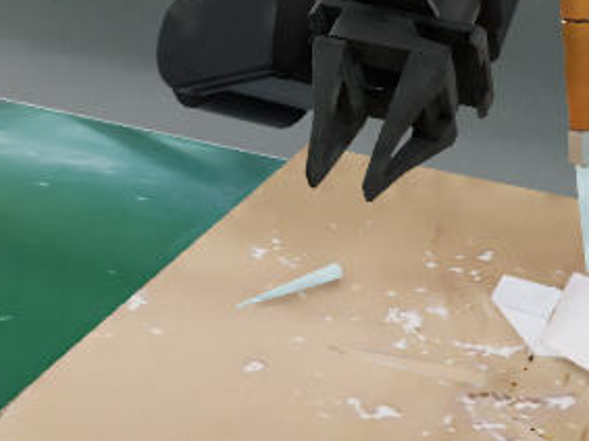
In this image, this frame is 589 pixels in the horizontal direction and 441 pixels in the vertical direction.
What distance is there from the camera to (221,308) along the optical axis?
656mm

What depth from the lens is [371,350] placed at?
626 mm

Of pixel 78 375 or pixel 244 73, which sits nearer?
pixel 78 375

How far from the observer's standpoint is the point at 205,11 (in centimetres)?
96.4

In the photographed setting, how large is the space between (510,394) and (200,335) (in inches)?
6.13

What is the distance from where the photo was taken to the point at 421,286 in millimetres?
689

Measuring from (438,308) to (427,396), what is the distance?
86mm

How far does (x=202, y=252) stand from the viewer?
28.02 inches

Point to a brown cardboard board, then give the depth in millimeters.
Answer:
(371, 394), 590 millimeters

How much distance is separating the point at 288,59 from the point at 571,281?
11.43 inches

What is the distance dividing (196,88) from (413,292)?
13.79 inches

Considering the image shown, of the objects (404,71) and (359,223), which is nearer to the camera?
(404,71)

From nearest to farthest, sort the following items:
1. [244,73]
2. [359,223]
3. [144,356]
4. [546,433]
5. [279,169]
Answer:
[546,433] < [144,356] < [359,223] < [279,169] < [244,73]

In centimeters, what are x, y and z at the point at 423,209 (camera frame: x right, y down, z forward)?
(8.0, -0.7, 78.1)

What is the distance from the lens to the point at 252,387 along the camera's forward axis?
1.936 feet

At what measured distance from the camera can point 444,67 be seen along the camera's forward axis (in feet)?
2.21

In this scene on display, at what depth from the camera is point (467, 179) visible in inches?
32.50

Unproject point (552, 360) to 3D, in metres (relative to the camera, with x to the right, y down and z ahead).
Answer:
(0.129, 0.070, 0.625)
